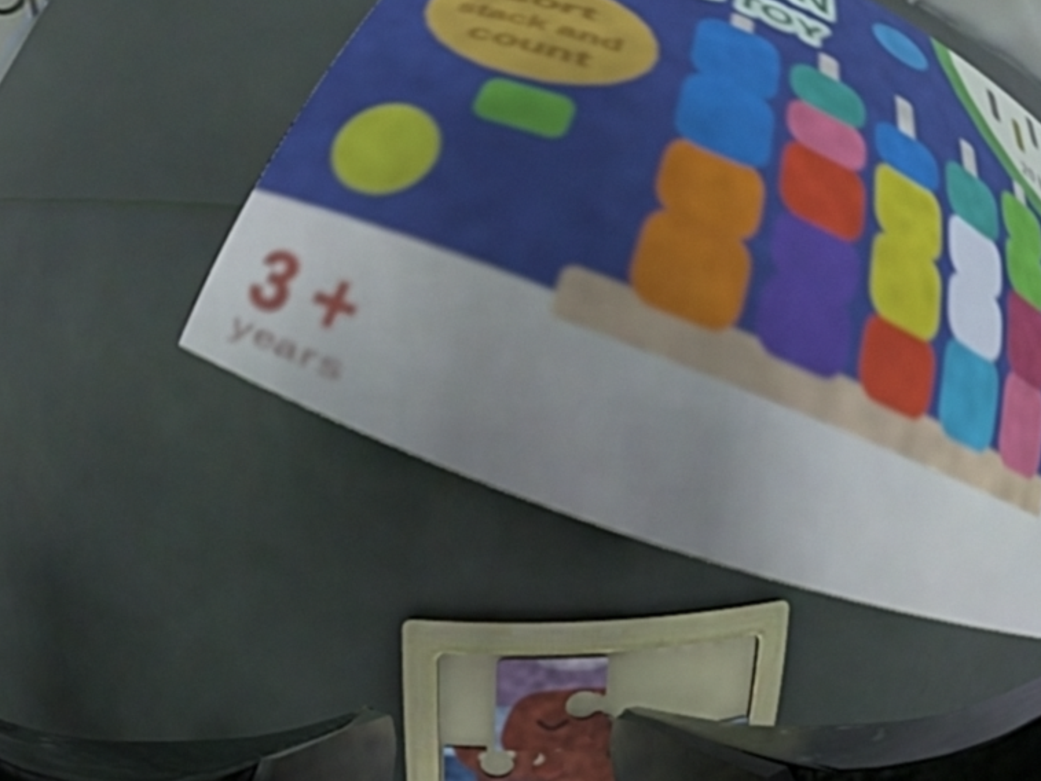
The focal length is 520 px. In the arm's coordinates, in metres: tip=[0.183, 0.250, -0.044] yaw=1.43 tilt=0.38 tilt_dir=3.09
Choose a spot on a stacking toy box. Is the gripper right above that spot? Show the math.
Stacking toy box: pixel (814, 296)
Spot straight below the gripper: (502, 632)
Error right in the image ~ 0.059 m
Error up in the image ~ 0.074 m
Image right, in the arm's axes = (cos(yaw), sin(yaw)) = (cos(1.43), sin(1.43)) = (0.140, 0.990)
Image up, in the arm's axes = (-sin(yaw), cos(yaw)) = (-0.990, 0.140)
Move = error right * image right + error up * image up = 0.059 * (0.140, 0.990) + 0.074 * (-0.990, 0.140) = (-0.065, 0.069) m
Target = tip + move = (0.183, 0.250) + (-0.065, 0.069) = (0.118, 0.319) m
Length of the move = sqrt((-0.065)**2 + 0.069**2) = 0.095 m
Lined up (within 0.02 m)? 0.095 >= 0.02, so no
